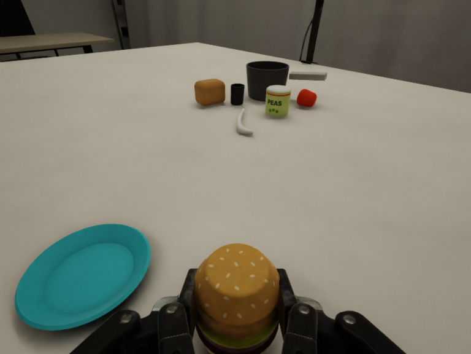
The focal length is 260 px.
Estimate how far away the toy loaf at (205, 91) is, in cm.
54.6
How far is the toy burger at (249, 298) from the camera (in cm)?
13.9
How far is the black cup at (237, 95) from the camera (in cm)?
56.7
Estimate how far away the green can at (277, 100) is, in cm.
48.8
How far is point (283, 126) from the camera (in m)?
0.469
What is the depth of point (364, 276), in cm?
21.3
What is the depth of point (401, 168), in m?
0.351
